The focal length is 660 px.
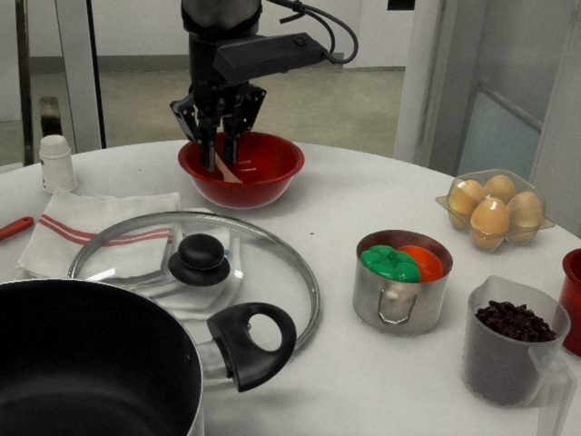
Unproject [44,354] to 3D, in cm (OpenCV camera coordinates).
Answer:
(-20.5, 11.4, 54.7)

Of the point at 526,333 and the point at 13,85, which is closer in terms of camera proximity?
the point at 526,333

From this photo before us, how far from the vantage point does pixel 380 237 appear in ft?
2.221

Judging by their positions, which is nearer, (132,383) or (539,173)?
(132,383)

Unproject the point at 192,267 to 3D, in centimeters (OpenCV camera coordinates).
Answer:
(-9.1, 4.6, 61.5)

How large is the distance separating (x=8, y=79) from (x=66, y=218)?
3.012ft

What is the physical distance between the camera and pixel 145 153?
966 mm

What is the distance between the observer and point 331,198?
2.864 feet

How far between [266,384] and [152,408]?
0.327ft

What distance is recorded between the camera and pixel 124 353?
541 mm

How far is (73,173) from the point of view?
2.786 feet

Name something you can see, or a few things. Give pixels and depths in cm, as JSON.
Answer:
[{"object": "measuring cup", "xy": [498, 369], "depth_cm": 53.5}, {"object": "steel container", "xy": [413, 315], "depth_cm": 62.2}, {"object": "white small bottle", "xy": [51, 170], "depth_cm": 82.7}]

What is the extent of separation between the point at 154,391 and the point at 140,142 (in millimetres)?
2286

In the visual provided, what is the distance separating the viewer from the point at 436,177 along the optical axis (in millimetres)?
943

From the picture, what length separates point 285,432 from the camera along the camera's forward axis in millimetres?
528

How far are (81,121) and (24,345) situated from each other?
124.8 cm

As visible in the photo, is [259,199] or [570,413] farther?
[259,199]

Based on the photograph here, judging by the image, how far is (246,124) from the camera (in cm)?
85.0
